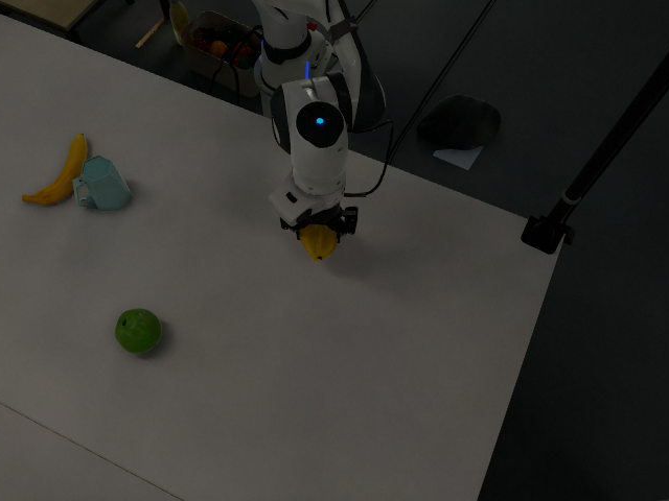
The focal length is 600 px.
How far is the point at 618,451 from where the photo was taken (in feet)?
5.944

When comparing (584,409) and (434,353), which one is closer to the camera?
(434,353)

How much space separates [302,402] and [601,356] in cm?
125.4

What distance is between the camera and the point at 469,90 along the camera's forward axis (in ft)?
8.119

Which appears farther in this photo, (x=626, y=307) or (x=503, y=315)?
(x=626, y=307)

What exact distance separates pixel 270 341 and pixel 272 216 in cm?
28.2

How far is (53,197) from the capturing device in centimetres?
128.4

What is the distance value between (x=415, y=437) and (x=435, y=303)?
269 millimetres

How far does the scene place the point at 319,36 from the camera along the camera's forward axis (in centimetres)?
161.3

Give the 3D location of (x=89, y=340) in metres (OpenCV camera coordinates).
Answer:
(-0.471, 0.174, 1.158)

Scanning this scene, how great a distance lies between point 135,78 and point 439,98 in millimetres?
1357

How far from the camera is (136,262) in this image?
123.8 cm

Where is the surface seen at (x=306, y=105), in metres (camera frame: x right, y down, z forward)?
(-0.040, -0.211, 0.877)

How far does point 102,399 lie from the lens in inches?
43.56

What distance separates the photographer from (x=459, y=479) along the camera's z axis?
1050mm

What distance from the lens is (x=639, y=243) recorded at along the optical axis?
7.050 feet

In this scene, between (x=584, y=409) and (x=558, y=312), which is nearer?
(x=584, y=409)
